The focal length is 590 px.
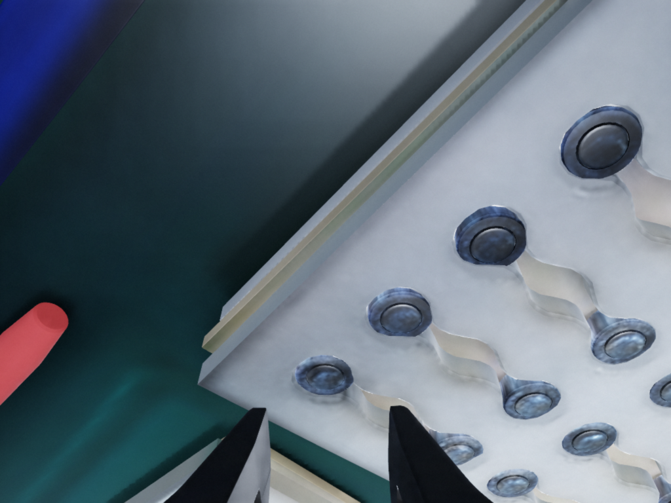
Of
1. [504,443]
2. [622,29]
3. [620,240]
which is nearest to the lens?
[622,29]

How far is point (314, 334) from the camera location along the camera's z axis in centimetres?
11.3

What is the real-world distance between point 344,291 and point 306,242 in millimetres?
12

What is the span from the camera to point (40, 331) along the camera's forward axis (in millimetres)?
133

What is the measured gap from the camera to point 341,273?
4.11 inches

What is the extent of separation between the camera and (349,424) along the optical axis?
0.129 meters

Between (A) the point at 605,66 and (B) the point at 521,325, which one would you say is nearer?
(A) the point at 605,66

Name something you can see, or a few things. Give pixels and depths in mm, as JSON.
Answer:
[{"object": "short metallic cylinder", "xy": [329, 382], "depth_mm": 121}, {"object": "round metallic cylinder", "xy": [510, 483], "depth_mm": 141}]

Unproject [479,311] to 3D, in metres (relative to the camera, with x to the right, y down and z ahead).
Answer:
(0.027, 0.011, 0.110)

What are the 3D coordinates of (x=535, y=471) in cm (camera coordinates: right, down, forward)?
(4.7, 5.2, 14.0)

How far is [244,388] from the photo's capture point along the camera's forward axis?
0.400 feet

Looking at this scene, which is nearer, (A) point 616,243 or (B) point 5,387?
(A) point 616,243

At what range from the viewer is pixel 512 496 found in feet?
0.477

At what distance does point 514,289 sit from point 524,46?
0.042 m

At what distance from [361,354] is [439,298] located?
20mm

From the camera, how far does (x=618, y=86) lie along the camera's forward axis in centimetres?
8.5

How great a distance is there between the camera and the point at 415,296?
108 millimetres
